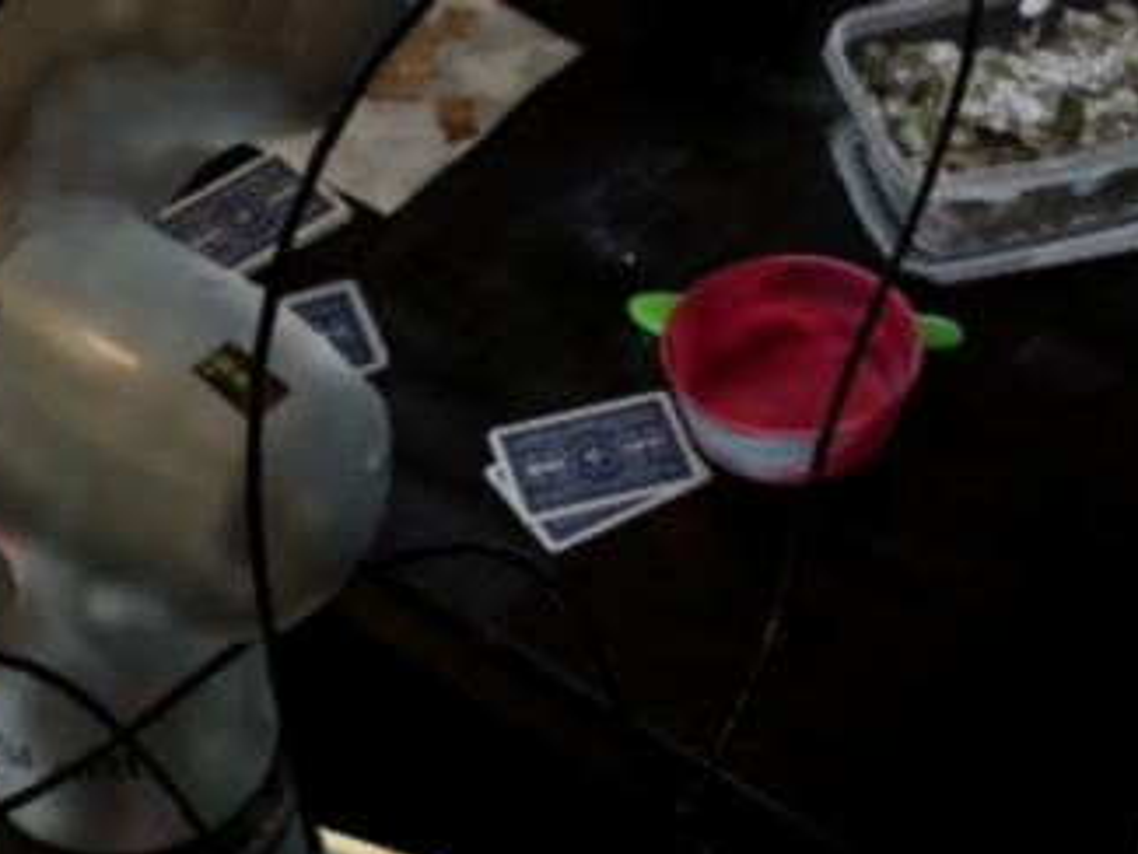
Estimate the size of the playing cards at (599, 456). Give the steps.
True span ≈ 9.4 cm
Edge pixels: (507, 500), (678, 419)
Span in pixels = √((678 - 507)² + (500 - 419)²) = 189 px
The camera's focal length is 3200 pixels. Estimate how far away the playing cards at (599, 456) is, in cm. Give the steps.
Depth = focal length × true span / span in pixels = 3200 × 9.4 / 189 = 159.2 cm
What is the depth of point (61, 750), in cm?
111.2
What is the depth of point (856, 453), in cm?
146.9
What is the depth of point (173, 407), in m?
0.960
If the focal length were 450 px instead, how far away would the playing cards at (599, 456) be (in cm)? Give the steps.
Depth = focal length × true span / span in pixels = 450 × 9.4 / 189 = 22.4 cm
